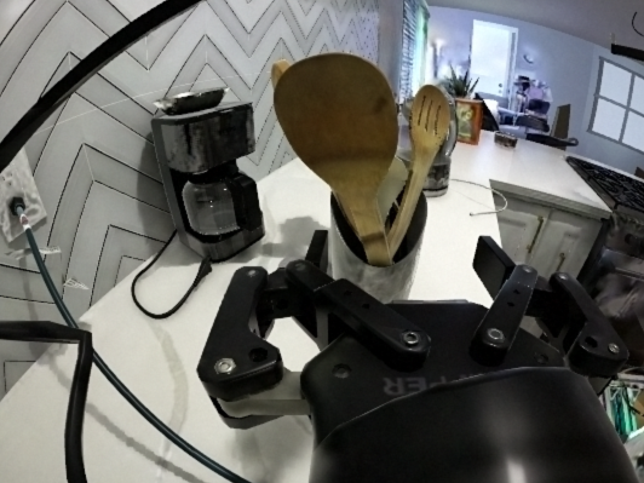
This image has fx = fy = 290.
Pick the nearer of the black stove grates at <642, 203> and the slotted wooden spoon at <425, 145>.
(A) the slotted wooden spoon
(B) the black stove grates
(A)
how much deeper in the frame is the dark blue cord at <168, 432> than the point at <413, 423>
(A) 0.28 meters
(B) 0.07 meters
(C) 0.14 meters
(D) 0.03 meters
(C)
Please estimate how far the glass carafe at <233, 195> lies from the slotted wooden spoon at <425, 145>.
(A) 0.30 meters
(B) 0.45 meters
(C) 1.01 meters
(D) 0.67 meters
(A)
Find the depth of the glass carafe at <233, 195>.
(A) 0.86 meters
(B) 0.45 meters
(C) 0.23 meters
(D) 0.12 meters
(B)
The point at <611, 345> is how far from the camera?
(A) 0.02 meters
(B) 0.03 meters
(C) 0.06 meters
(C)
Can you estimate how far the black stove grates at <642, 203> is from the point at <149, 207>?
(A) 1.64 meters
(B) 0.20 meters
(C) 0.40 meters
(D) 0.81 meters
(A)
